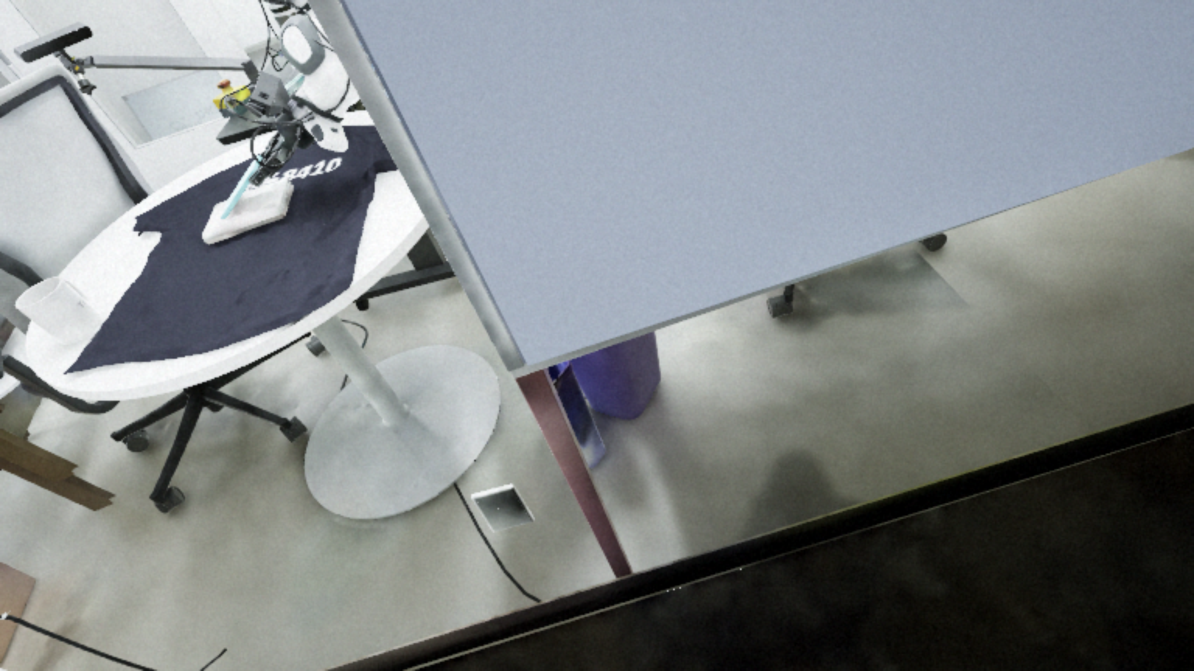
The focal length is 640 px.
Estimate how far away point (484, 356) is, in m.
1.986
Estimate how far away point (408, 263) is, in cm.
246.1
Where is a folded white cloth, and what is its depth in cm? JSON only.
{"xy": [260, 201], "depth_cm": 132.3}
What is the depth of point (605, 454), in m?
1.619
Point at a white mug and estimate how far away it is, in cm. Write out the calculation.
Position in the image: (56, 317)
Opposite edges: (35, 286), (86, 336)
Apparent span = sqrt((86 - 35)^2 + (336 - 286)^2) = 71 px
Physical span ≈ 12.7 cm
Depth = focal length * physical span / apparent span = 640 * 12.7 / 71 = 114.5 cm
